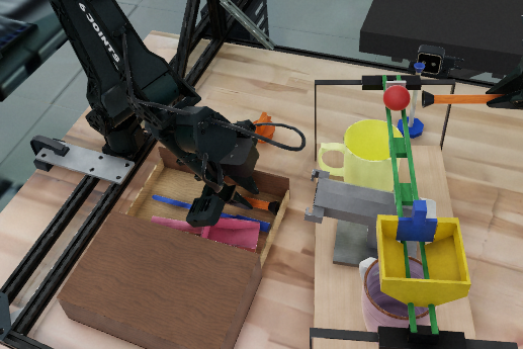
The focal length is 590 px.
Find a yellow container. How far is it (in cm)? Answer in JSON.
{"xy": [454, 283], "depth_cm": 57.1}
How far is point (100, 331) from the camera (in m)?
0.847
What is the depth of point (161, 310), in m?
0.793
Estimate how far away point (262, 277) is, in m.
0.876
